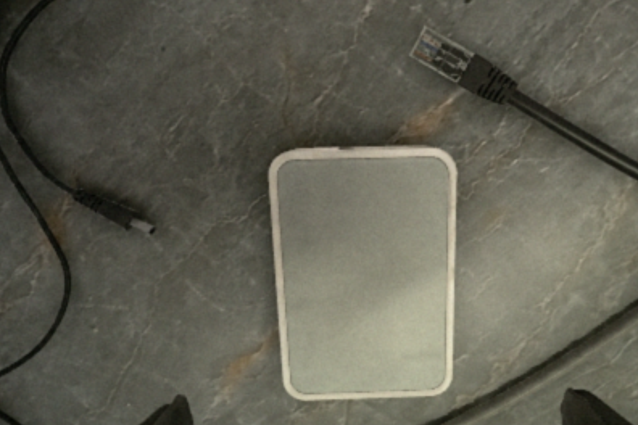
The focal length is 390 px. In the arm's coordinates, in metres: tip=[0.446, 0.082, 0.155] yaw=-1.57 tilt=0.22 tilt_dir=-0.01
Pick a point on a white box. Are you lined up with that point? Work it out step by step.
White box: at (374, 292)
Spot straight below the gripper: (370, 311)
Error right in the image: about 0.002 m
Error up in the image: about 0.008 m
Image right, in the arm's axes = (cos(yaw), sin(yaw)) = (cos(-1.57), sin(-1.57)) = (0.001, -1.000)
Image up, in the arm's axes = (-sin(yaw), cos(yaw)) = (1.000, 0.001)
Move = error right * image right + error up * image up = 0.002 * (0.001, -1.000) + 0.008 * (1.000, 0.001) = (0.008, -0.002) m
Target = tip + move = (0.446, 0.082) + (0.008, -0.002) = (0.454, 0.080) m
Length of the move = sqrt(0.008^2 + (-0.002)^2) = 0.008 m
Lined up (within 0.02 m)? 0.008 < 0.02, so yes
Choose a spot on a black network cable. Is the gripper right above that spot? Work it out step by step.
Black network cable: at (440, 55)
Spot straight below the gripper: (370, 311)
Error right in the image: about 0.028 m
Error up in the image: about 0.097 m
Image right, in the arm's axes = (cos(yaw), sin(yaw)) = (cos(-1.57), sin(-1.57)) = (0.001, -1.000)
Image up, in the arm's axes = (-sin(yaw), cos(yaw)) = (1.000, 0.001)
Move = error right * image right + error up * image up = 0.028 * (0.001, -1.000) + 0.097 * (1.000, 0.001) = (0.097, -0.028) m
Target = tip + move = (0.446, 0.082) + (0.097, -0.028) = (0.543, 0.054) m
Length of the move = sqrt(0.097^2 + (-0.028)^2) = 0.101 m
Lined up (within 0.02 m)? 0.101 >= 0.02, so no
